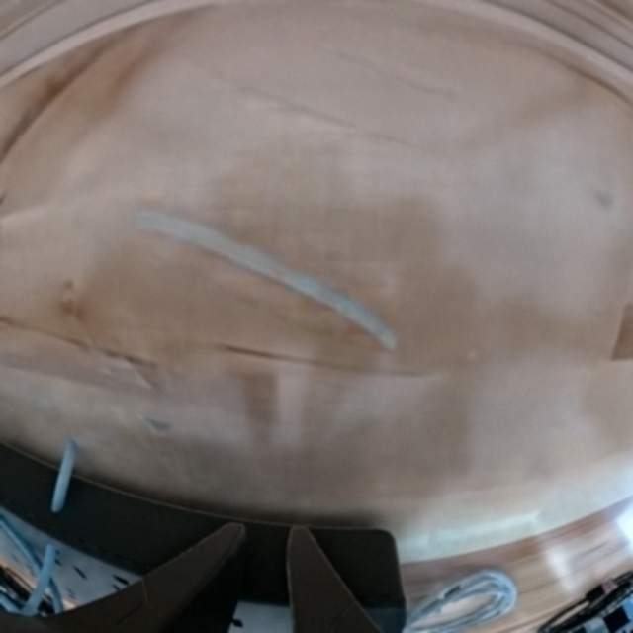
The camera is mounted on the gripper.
depth at the spot at pixel 401,510: 3.6 inches
depth at the spot at pixel 536,564: 4.5 inches
depth at the light blue cable located at 48,554: 2.4 inches
